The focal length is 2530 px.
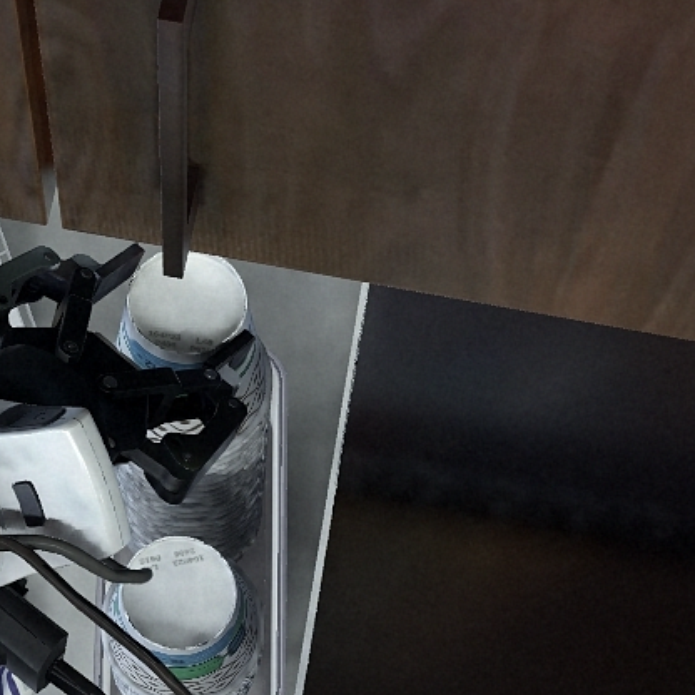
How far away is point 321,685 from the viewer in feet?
3.548

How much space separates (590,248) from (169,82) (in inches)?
8.19

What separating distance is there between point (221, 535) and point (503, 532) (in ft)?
1.287

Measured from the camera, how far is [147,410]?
1.173 m

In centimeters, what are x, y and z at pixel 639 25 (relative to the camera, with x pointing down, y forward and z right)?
(-9.4, 74.2, 8.5)

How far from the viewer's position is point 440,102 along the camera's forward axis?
813mm

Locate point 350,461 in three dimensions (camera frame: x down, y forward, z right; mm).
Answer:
(50, 1115, 1)

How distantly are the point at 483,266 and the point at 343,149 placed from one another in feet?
0.333

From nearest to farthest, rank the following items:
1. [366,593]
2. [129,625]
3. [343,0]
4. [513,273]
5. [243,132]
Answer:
[343,0]
[243,132]
[513,273]
[366,593]
[129,625]

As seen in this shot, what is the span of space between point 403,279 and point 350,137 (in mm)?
125

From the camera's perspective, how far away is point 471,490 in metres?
1.114

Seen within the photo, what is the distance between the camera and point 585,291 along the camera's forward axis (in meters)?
0.946

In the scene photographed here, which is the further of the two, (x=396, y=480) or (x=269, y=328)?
(x=269, y=328)

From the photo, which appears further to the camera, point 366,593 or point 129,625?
point 129,625

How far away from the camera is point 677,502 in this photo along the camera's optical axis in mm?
1118

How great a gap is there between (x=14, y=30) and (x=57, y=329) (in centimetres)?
37.6

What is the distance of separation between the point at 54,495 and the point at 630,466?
0.844 ft

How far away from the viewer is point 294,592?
155.2 centimetres

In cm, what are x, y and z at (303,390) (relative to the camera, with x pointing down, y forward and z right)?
(2.7, 159.4, -2.8)

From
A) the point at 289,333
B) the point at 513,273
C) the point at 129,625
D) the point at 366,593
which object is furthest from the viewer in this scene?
the point at 289,333

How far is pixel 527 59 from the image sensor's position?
30.49 inches

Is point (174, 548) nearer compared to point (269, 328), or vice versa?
point (174, 548)

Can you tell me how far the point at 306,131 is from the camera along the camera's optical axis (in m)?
0.851
